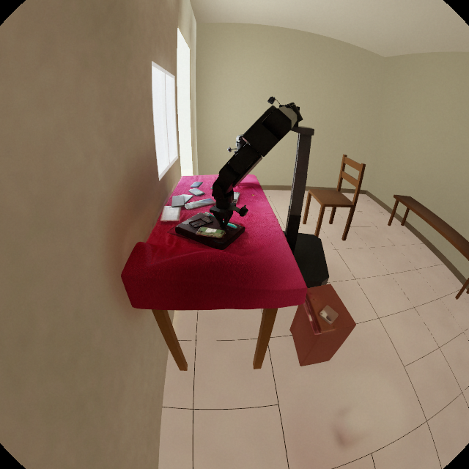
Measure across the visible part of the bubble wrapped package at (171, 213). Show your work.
Physical span ≈ 9.2 cm
Endpoints: (162, 213), (180, 213)
Span in the image = 180 - 162 = 18 px
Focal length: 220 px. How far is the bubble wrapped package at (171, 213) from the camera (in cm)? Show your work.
Distance from the camera = focal length * physical span / span in the image = 220 * 9.2 / 18 = 112.4 cm
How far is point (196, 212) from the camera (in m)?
1.08
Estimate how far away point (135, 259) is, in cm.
64.0
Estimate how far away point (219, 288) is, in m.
0.62
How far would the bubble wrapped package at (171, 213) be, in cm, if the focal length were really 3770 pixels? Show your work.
Distance from the camera = focal length * physical span / span in the image = 3770 * 9.2 / 18 = 1926.9 cm
